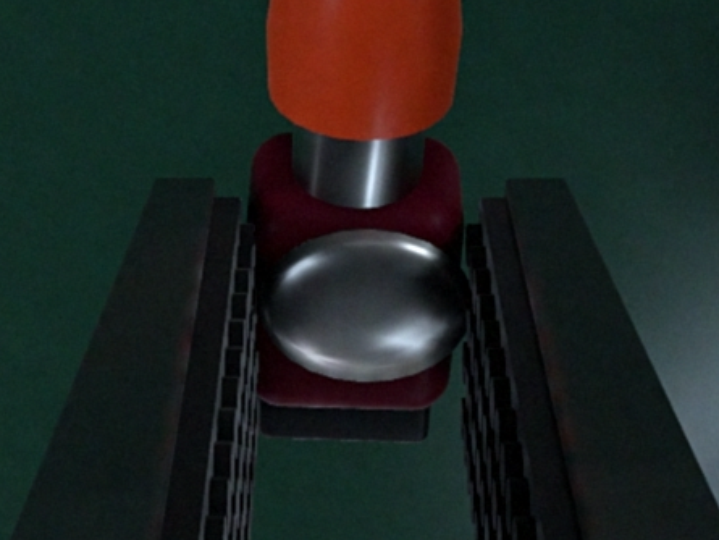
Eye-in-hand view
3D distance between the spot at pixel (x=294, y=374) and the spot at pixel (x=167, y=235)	1.9cm
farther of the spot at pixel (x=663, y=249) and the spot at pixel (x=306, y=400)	the spot at pixel (x=663, y=249)
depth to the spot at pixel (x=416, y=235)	13.3cm
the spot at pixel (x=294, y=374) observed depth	14.0cm
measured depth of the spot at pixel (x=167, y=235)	12.6cm
